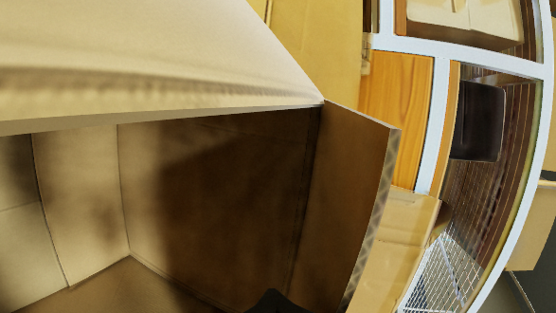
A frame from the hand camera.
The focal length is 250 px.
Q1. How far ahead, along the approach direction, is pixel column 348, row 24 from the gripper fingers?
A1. 216 mm

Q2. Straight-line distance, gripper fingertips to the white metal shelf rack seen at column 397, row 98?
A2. 329 mm

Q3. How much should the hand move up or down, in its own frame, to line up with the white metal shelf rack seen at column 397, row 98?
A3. Up: 143 mm

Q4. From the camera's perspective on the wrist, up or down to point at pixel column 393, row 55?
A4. Up

